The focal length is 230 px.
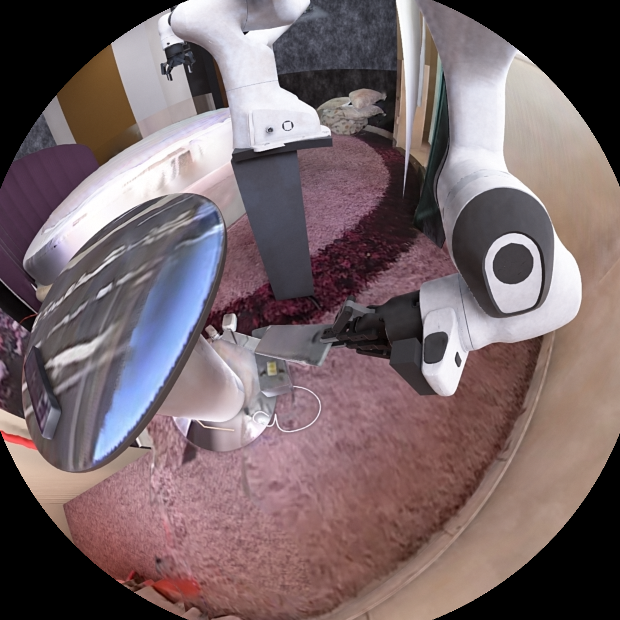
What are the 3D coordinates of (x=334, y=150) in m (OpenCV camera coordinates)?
(0.212, -1.405, 1.684)

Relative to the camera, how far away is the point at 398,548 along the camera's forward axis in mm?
347

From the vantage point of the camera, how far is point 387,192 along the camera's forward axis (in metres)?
1.207

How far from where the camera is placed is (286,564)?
0.346m

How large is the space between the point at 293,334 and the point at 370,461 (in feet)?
1.374

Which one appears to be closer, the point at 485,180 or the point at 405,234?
the point at 485,180

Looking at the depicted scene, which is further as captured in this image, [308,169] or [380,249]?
[308,169]

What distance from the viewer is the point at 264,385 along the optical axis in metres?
0.577

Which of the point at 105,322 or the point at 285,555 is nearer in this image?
the point at 105,322

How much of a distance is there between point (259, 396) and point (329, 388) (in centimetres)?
20.6

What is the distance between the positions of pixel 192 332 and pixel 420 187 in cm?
155.1

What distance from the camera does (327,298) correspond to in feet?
2.669

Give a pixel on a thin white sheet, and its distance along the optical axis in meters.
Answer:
(413,77), 0.568 meters

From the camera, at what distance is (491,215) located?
0.340ft

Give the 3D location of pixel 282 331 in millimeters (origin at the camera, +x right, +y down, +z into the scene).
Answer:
(-57, 45, 474)

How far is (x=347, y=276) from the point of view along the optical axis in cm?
86.2

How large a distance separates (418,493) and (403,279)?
29.21 inches

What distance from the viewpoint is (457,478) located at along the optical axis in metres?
0.435
